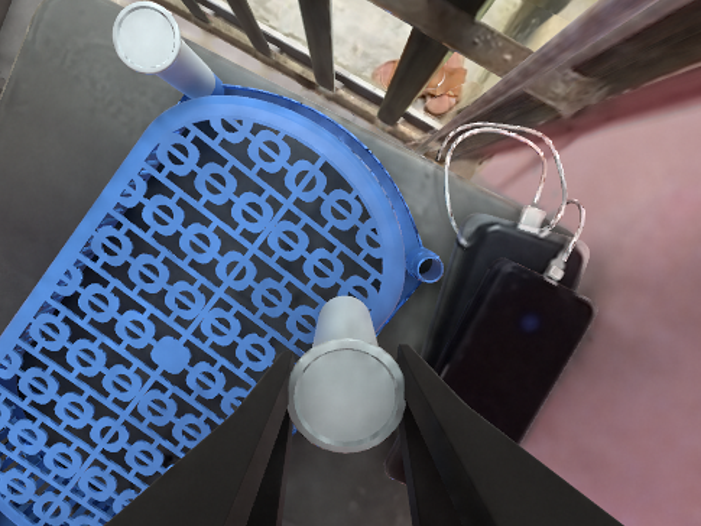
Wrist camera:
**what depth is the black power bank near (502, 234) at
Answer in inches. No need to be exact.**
Somewhere near 10 inches.

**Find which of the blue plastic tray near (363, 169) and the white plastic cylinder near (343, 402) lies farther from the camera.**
The blue plastic tray, it's more distant.

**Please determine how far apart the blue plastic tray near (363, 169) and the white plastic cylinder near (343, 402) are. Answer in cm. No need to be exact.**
roughly 15 centimetres

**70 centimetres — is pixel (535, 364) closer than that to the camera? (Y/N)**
Y.

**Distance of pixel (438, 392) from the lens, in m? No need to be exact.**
The camera is 0.08 metres from pixel (438, 392).

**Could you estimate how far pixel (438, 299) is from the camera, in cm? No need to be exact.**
That's 28 centimetres.

